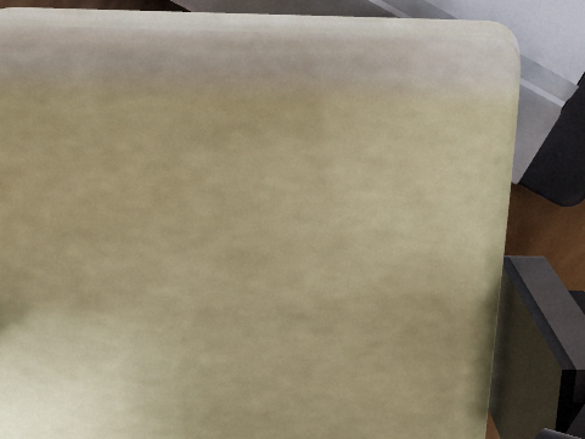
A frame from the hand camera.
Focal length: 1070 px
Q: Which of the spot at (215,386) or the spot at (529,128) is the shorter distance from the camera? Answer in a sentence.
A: Comparing the spot at (215,386) and the spot at (529,128), the smaller distance from the camera belongs to the spot at (215,386).
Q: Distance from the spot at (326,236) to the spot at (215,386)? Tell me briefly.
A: Straight-line distance, the spot at (215,386) to the spot at (326,236): 26mm.
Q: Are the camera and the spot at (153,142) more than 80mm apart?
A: Yes
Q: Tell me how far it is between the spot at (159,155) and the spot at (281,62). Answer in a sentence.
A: The spot at (281,62) lies at a distance from the spot at (159,155) of about 19mm.
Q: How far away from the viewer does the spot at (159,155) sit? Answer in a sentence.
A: The camera sees the spot at (159,155) at a depth of 132mm.
